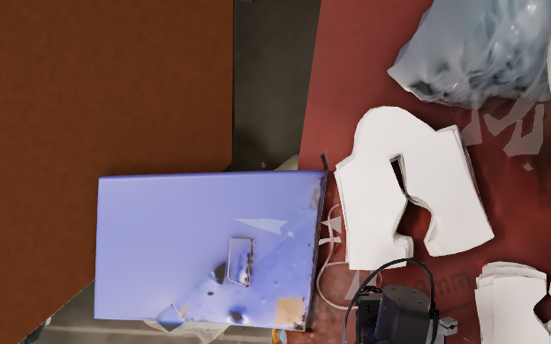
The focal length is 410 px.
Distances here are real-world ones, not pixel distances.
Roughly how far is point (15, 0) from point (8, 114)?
0.627 feet

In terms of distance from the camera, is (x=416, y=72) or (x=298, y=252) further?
(x=298, y=252)

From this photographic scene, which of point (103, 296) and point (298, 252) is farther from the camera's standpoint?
point (103, 296)

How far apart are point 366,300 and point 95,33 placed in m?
0.609

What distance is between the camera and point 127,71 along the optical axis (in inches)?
27.46

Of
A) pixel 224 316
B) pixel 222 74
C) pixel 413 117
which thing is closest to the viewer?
pixel 413 117

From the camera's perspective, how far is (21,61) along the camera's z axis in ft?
2.327

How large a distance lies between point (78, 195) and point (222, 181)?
26.3 cm

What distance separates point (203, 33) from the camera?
67.8 cm

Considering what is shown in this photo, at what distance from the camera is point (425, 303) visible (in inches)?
18.70

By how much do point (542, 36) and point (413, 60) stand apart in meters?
0.195

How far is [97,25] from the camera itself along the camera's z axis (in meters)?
0.690

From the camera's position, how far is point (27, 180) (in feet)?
2.431

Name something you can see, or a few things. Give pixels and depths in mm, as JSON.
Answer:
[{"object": "light blue rectangular slab", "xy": [178, 273], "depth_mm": 723}]

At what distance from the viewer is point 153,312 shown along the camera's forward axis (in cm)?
73.9

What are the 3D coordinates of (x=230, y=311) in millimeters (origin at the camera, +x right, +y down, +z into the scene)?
(-76, 244, 727)

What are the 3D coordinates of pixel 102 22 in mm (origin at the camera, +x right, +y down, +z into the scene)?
(-286, -251, 688)

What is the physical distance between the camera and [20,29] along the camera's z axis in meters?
0.701
